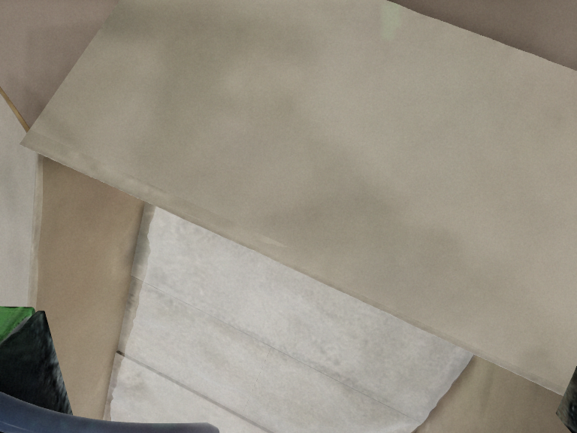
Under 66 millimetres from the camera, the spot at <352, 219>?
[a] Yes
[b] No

b

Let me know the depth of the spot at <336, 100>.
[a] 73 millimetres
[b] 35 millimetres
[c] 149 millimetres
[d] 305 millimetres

c

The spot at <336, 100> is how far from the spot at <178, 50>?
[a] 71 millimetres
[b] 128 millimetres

a

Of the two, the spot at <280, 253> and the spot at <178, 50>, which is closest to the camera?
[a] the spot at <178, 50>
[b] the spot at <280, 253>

b

